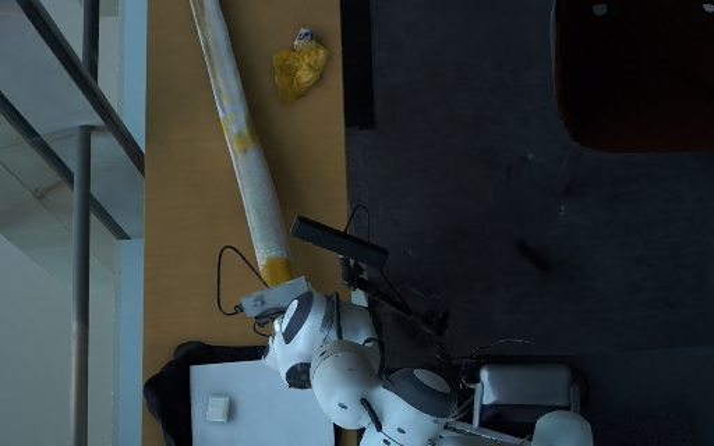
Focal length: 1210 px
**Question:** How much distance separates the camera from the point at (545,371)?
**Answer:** ~8.1 ft

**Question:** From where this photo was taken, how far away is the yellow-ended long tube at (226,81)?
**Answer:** ~9.0 ft

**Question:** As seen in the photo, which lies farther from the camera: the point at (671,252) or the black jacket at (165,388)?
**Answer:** the point at (671,252)

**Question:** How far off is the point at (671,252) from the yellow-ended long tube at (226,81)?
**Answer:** ~4.6 ft

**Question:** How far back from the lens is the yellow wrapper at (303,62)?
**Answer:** ~9.2 ft

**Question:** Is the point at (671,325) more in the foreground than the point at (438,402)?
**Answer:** no

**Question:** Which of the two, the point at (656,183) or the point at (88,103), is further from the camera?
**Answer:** the point at (656,183)

